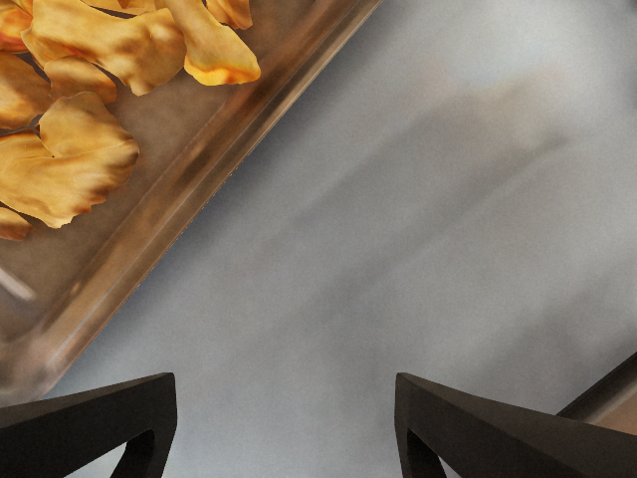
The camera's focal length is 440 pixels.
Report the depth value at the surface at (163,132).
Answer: Estimated at 19.5 cm.
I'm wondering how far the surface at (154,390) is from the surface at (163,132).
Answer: That's roughly 13.4 cm.
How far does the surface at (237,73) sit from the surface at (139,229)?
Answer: It comes to 7.8 cm.
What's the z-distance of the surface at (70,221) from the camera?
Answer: Estimated at 19.2 cm.
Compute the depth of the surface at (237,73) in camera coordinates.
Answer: I'd say 18.8 cm.
